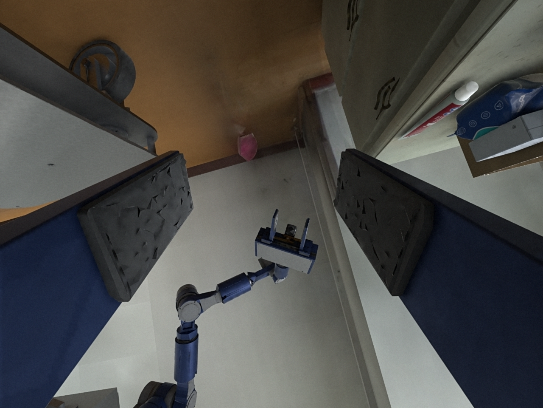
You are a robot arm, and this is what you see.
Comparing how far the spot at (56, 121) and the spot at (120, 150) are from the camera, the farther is the spot at (120, 150).
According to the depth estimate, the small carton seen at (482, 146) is 32.3 centimetres from the camera.
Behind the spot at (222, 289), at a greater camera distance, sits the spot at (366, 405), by 56.4 centimetres.
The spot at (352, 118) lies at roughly 56.3 centimetres from the camera.
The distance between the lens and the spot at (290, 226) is 53.0 centimetres.
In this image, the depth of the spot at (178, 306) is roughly 59.4 centimetres.
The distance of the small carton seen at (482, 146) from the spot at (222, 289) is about 64.2 centimetres.
